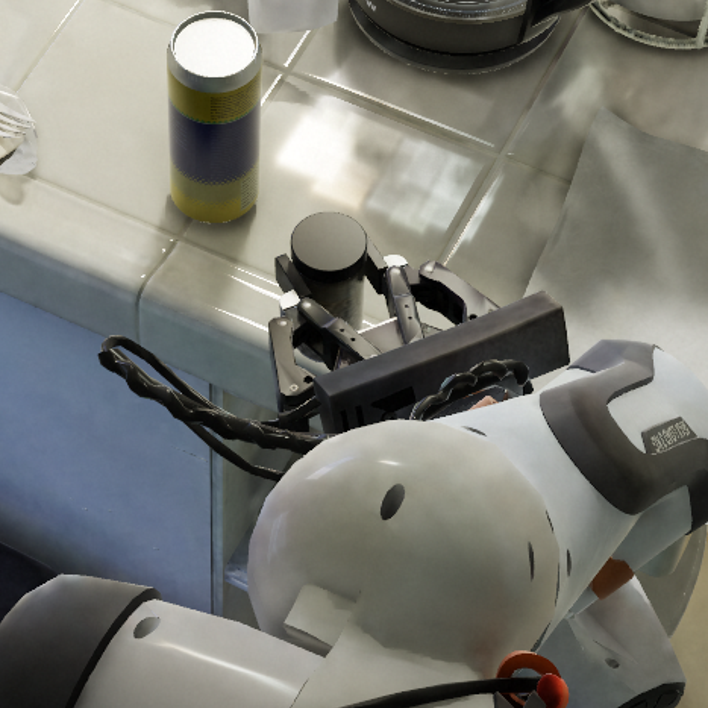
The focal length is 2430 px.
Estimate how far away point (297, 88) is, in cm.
160.2
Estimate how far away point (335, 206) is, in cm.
154.9
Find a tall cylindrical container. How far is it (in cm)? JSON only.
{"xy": [205, 49], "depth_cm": 143.6}
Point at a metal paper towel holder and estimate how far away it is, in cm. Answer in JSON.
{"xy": [605, 15], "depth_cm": 162.6}
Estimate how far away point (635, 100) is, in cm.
159.6
